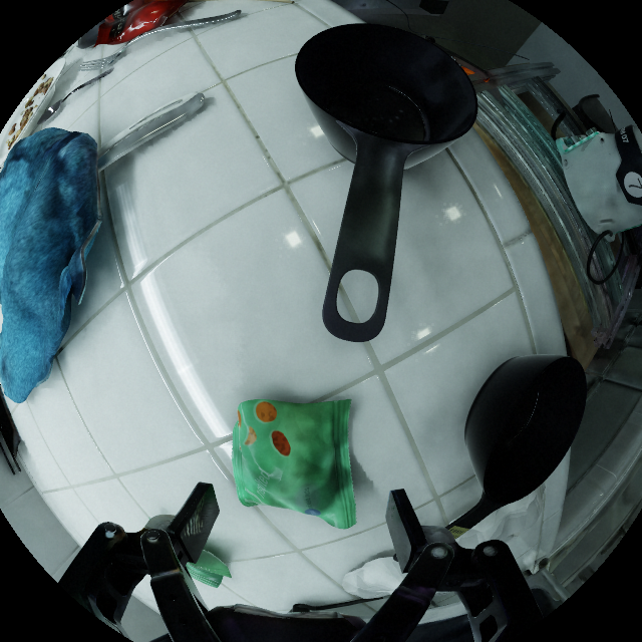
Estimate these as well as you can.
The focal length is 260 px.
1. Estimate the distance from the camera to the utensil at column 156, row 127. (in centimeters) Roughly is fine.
11 cm.
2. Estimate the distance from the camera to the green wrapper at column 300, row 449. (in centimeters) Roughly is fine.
12 cm.
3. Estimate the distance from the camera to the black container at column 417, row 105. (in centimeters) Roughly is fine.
12 cm.
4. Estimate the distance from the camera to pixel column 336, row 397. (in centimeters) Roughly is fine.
13 cm.
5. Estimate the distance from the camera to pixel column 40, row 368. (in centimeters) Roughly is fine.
12 cm.
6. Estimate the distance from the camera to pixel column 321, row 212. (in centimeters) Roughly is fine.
12 cm.
